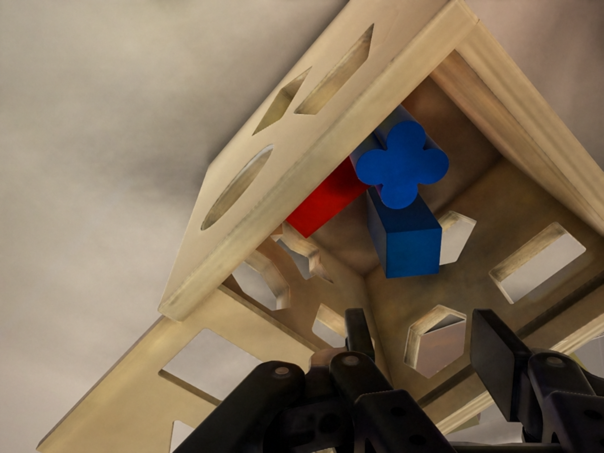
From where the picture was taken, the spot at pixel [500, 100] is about 131mm away.
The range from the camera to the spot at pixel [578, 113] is 282mm.
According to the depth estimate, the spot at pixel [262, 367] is 117mm from the camera.
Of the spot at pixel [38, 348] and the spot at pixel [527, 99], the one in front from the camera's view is the spot at pixel [527, 99].
